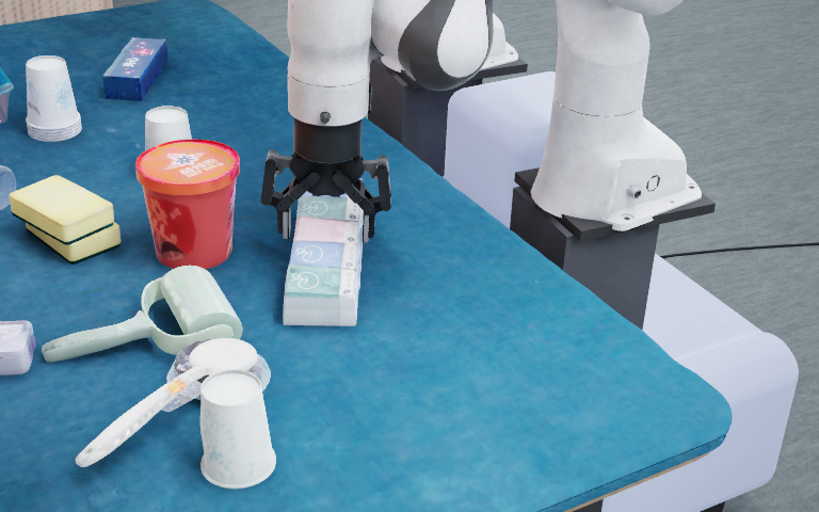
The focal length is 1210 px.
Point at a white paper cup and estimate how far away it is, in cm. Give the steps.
Position in the image: (242, 438)
Edges: (238, 370), (238, 488)
Size in pixels = 488 − 370 = 118 px
Real size ≈ 10.6 cm
Distance from the camera = focal length × real size ÷ size in pixels = 1210 × 10.6 ÷ 118 = 108.7 cm
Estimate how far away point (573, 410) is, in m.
1.210
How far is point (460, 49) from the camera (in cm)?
122.0
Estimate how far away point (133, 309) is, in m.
1.336
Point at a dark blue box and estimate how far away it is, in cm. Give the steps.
Position in the image: (135, 78)
Edges: (117, 56), (154, 81)
Size in pixels = √((154 − 117)² + (81 − 56)²) = 45 px
Real size ≈ 6.6 cm
Distance from the camera = focal length × real size ÷ size in pixels = 1210 × 6.6 ÷ 45 = 177.5 cm
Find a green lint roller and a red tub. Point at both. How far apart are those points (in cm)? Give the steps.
Green lint roller: at (185, 292), depth ≈ 128.0 cm
Red tub: at (173, 225), depth ≈ 137.3 cm
Offset in the image plane ≈ 7.9 cm
Depth offset = 137.3 − 128.0 = 9.3 cm
Straight-line distance = √(offset in the image plane² + depth offset²) = √(7.9² + 9.3²) = 12.2 cm
